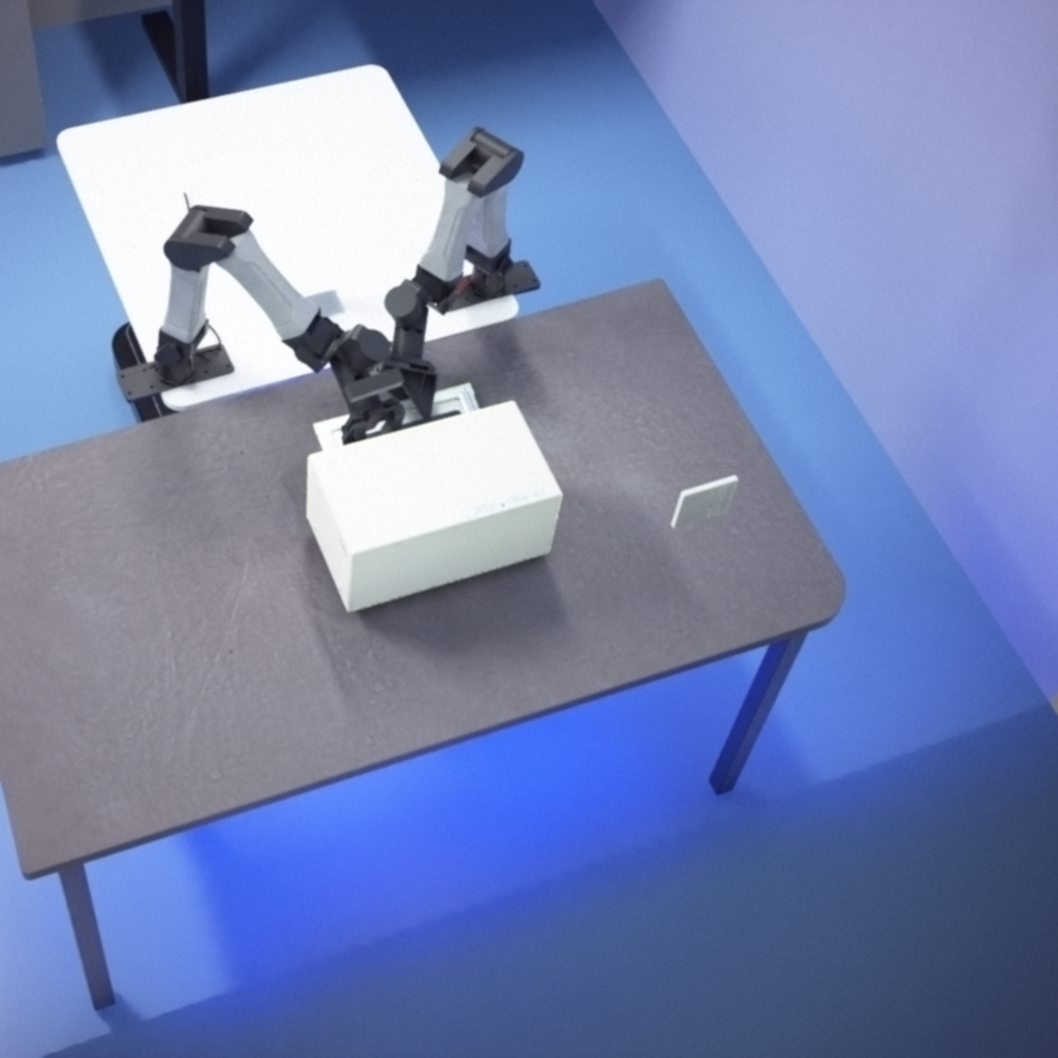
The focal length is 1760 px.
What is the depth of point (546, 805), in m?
3.574
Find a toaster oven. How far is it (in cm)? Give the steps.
Position in the image: (402, 516)
Edge pixels: (311, 525), (542, 456)
Size in pixels = √((542 − 311)² + (525 − 456)²) = 241 px
True size ≈ 39.4 cm
Distance = focal length × true size ÷ size in pixels = 1760 × 39.4 ÷ 241 = 287.7 cm
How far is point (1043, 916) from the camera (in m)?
3.563
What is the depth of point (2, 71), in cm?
413.0
